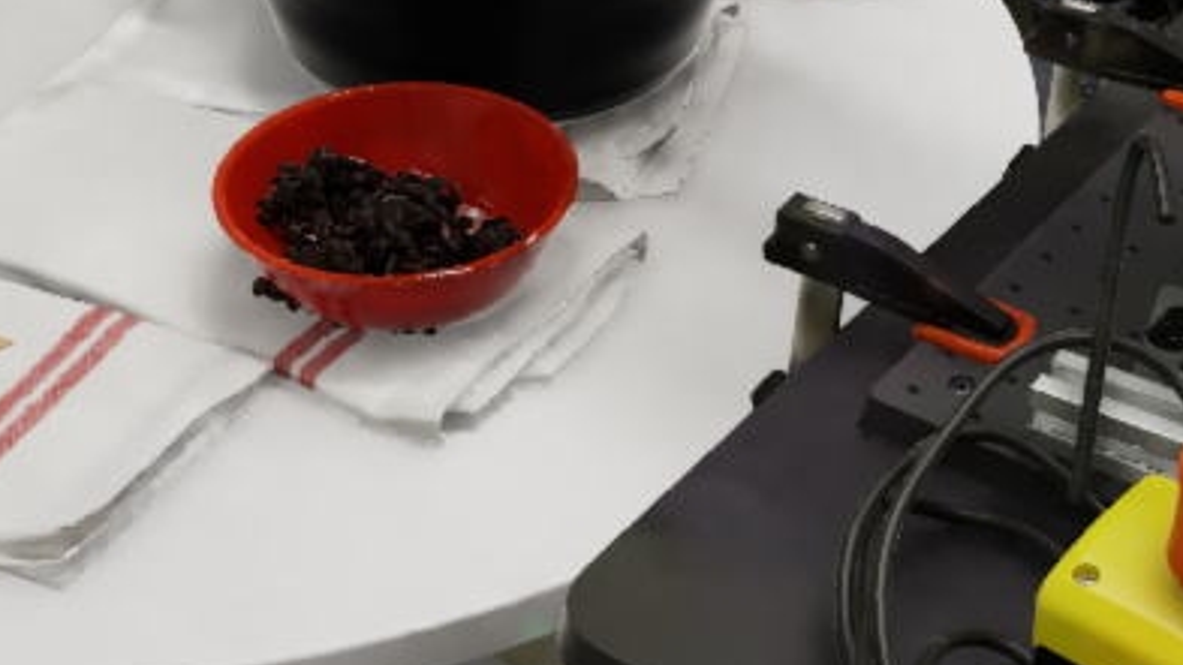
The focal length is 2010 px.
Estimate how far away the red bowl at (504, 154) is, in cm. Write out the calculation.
Actual span ≈ 15.4 cm
Opposite edges: (214, 206), (571, 206)
Apparent span = 571 - 214 = 357 px
Depth = focal length · actual span / apparent span = 2010 · 15.4 / 357 = 86.7 cm
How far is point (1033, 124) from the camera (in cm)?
108.3
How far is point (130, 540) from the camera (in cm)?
79.7
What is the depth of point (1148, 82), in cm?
87.6
